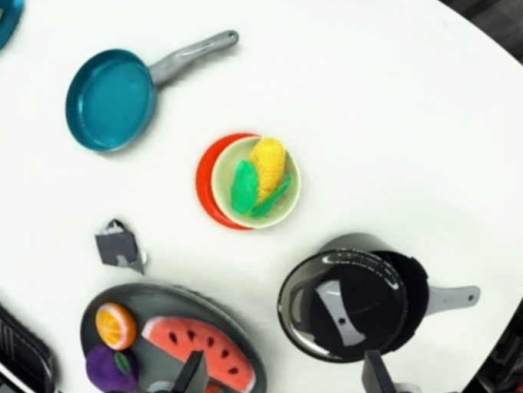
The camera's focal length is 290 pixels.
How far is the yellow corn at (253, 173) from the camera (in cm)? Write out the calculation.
Physical size ≈ 4.7 cm
Edge pixels: (239, 162), (281, 194)
Size in the image = √((281 − 239)² + (194 − 162)²) = 53 px
Distance from the camera = focal length × physical size ÷ size in the image = 290 × 4.7 ÷ 53 = 25.7 cm
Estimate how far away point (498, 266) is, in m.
0.326
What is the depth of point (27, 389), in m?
0.335
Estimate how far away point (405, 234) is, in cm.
31.2
